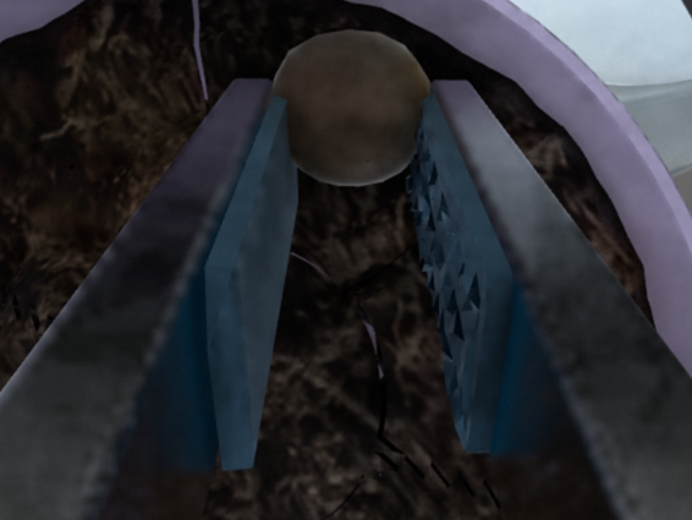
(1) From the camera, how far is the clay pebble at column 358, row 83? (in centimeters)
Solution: About 7.7 cm
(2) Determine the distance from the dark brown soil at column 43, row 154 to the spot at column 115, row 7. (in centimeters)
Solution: About 3.0 cm
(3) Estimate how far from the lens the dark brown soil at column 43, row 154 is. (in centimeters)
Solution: About 11.3 cm
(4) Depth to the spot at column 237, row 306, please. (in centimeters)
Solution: About 4.6 cm
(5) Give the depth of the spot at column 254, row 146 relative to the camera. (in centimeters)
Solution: About 6.4 cm
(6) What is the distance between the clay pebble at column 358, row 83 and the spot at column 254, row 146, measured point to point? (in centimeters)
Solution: About 2.0 cm
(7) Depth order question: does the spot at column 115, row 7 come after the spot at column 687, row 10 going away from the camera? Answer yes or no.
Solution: No
